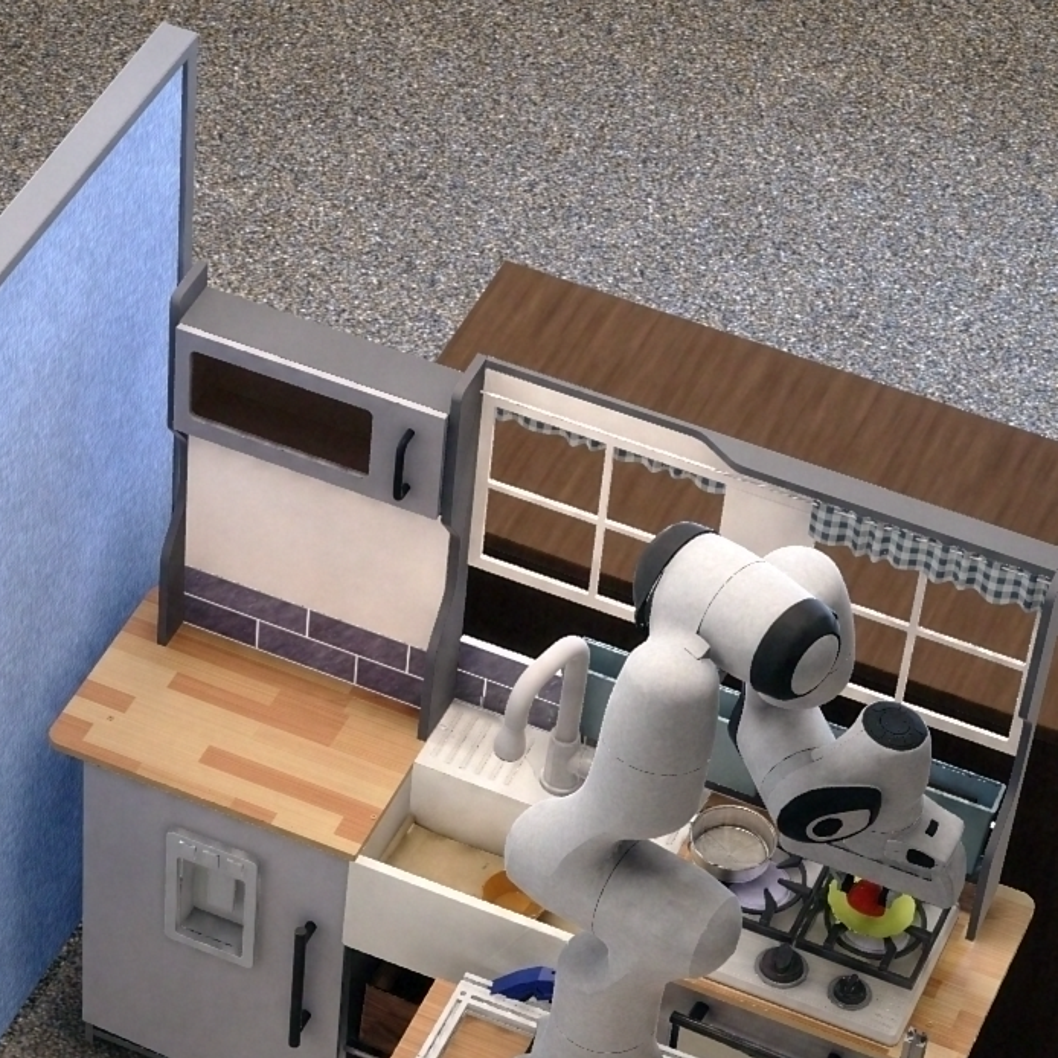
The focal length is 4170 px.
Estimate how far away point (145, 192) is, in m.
4.595
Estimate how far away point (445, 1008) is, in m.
4.490
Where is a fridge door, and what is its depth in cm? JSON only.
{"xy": [179, 974], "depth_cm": 496.2}
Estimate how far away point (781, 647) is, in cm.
394.3
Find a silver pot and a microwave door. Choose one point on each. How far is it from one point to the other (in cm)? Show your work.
Silver pot: at (749, 834), depth ≈ 466.9 cm
Microwave door: at (230, 394), depth ≈ 458.4 cm
Offset in the image plane ≈ 75.8 cm
Depth offset = 466.9 - 458.4 = 8.5 cm
Straight-line distance = √(offset in the image plane² + depth offset²) = √(75.8² + 8.5²) = 76.3 cm
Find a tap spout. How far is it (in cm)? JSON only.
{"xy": [514, 750], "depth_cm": 457.8}
